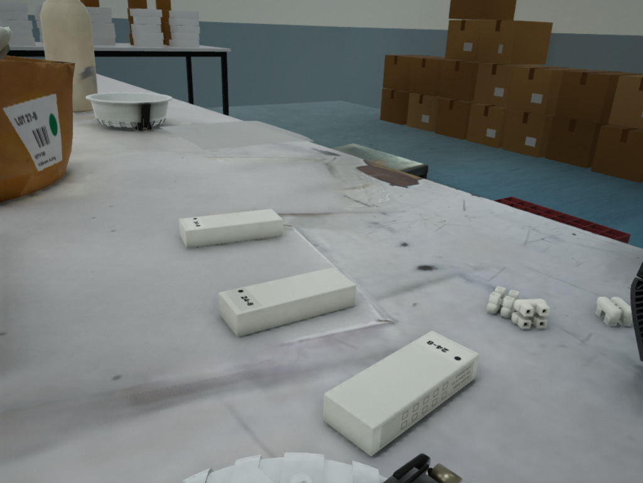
Operator: is the white wire connector clip at x=533, y=309 closer than 19 centimetres to the camera
Format: JSON
Robot: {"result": false}
Operator: Assess if the white round light at x=143, y=113 is at a larger distance from the camera than the led driver at x=364, y=422. Format: JSON
Robot: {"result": true}
Operator: Estimate depth: the loose terminal block at x=501, y=300. Answer in cm. Format: JSON
Robot: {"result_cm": 40.0}
Operator: Out of the surface at x=174, y=364 and the surface at x=315, y=433, which one is the farther away? Format: JSON
Robot: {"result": "surface at x=174, y=364"}
